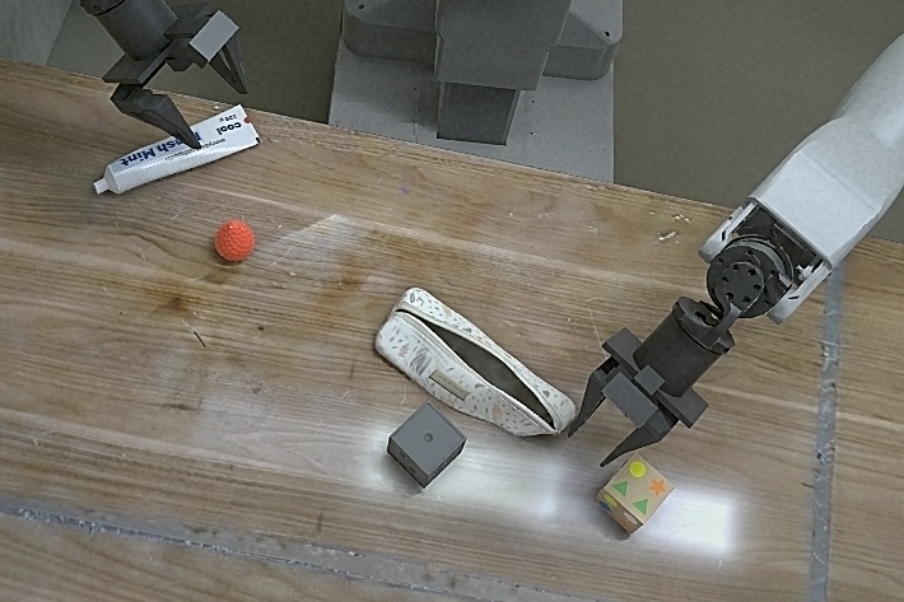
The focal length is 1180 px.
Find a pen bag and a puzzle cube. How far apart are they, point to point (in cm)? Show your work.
Pen bag: at (457, 381), depth ≈ 118.5 cm
Puzzle cube: at (642, 500), depth ≈ 113.3 cm
Gap across the image ≈ 20.6 cm
Depth gap = 118.5 − 113.3 = 5.2 cm
Total distance = √(gap across the image² + depth gap²) = √(20.6² + 5.2²) = 21.2 cm
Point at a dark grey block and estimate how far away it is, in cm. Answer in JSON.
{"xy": [427, 437], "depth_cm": 113.9}
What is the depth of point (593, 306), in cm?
126.9
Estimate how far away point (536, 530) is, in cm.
116.2
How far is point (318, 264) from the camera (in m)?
1.260
